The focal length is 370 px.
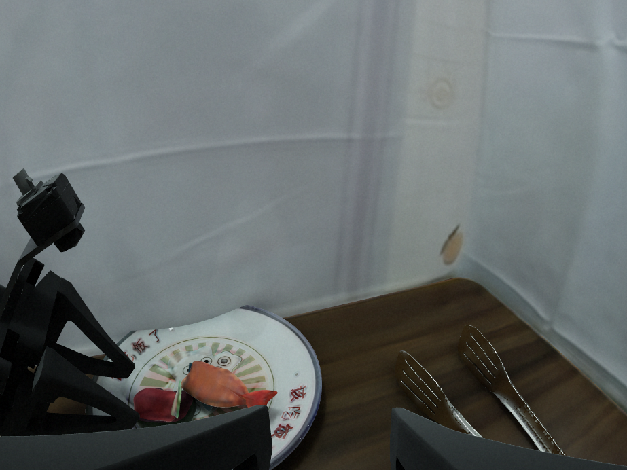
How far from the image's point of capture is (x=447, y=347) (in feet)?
1.033

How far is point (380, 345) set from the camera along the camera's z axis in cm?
32.3

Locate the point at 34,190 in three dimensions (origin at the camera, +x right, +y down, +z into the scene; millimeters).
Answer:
(-135, -24, 146)

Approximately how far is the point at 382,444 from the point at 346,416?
0.036 metres

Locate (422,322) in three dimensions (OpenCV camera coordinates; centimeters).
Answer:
(10.7, 8.6, 34.9)

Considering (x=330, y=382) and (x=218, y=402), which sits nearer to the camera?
(x=218, y=402)

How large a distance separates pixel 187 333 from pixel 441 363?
231 mm

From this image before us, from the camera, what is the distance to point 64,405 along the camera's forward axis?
0.831 feet

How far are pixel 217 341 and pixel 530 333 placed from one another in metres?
0.304

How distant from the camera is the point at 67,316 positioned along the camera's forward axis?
0.663 feet

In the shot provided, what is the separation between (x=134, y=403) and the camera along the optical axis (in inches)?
9.22

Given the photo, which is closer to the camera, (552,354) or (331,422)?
(331,422)

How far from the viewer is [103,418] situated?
186 millimetres

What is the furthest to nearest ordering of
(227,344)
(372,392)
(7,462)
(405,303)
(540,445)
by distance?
(405,303) > (227,344) > (372,392) > (540,445) > (7,462)

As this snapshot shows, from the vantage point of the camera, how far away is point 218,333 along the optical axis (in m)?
0.324

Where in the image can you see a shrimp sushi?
(222, 384)

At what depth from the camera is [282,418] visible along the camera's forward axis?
0.239 metres

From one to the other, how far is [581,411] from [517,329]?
0.375 ft
